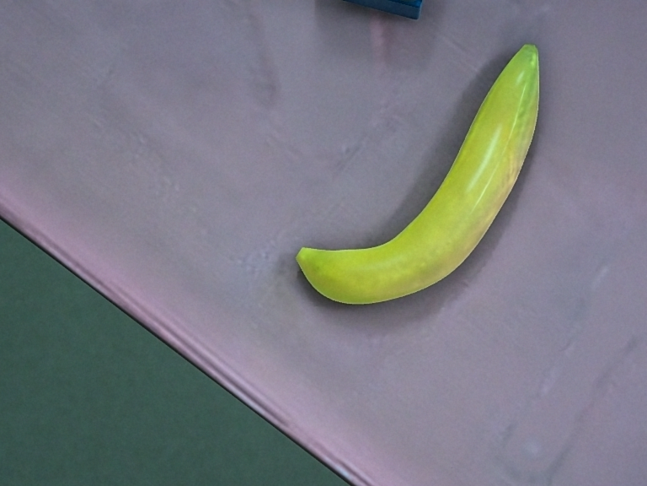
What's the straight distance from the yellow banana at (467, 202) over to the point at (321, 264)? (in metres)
0.1 metres.
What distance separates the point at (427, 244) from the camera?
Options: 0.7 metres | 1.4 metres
1.4 metres
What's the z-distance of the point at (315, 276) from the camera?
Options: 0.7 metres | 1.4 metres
1.4 metres
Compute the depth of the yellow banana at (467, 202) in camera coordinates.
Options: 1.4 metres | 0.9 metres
1.4 metres
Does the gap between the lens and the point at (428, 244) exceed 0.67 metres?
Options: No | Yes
Yes
